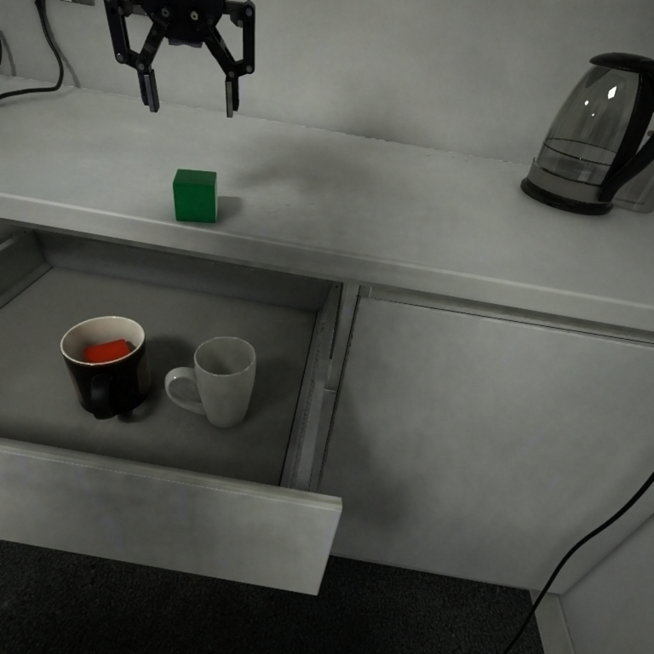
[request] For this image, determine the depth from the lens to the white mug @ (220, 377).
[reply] 476 mm
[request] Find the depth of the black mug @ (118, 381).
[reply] 507 mm
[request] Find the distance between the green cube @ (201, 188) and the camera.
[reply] 522 mm
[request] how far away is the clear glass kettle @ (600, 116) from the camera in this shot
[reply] 694 mm
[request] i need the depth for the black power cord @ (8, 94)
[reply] 827 mm
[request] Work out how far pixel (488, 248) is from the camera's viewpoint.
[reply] 606 mm
